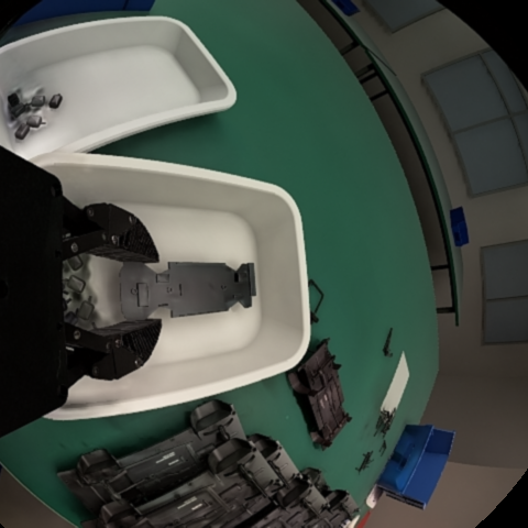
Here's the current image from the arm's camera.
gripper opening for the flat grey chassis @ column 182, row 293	2 inches
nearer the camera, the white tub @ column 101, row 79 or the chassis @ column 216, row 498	The chassis
